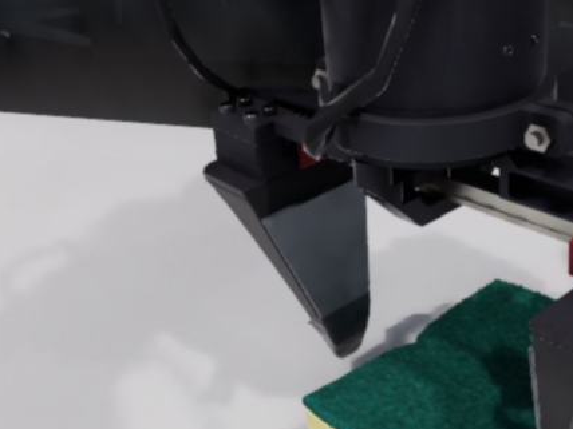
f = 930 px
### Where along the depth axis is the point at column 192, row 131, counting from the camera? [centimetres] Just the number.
59.6

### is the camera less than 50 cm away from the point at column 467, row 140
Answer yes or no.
Yes.

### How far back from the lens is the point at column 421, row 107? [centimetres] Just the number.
22.6

